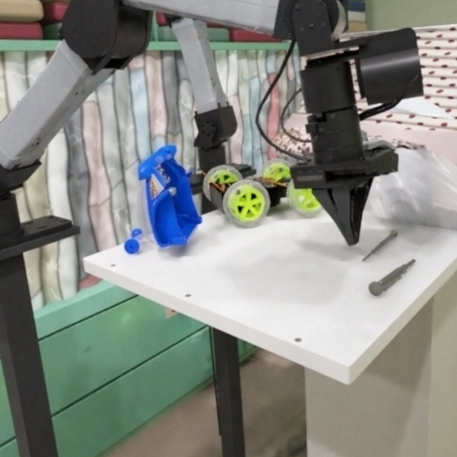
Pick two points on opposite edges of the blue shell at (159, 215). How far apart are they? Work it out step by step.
True size ≈ 11.6 cm
Endpoints: (149, 157), (165, 247)
Size in the image = sqrt((165 - 149)^2 + (247 - 157)^2) = 91 px
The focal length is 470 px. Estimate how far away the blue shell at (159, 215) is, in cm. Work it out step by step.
Distance from the camera = focal length * true size / size in the image = 470 * 11.6 / 91 = 59.9 cm
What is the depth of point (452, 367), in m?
0.67
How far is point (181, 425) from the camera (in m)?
1.65
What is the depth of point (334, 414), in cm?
72.4
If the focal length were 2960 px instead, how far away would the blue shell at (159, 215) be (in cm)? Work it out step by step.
Distance from the camera = focal length * true size / size in the image = 2960 * 11.6 / 91 = 377.3 cm
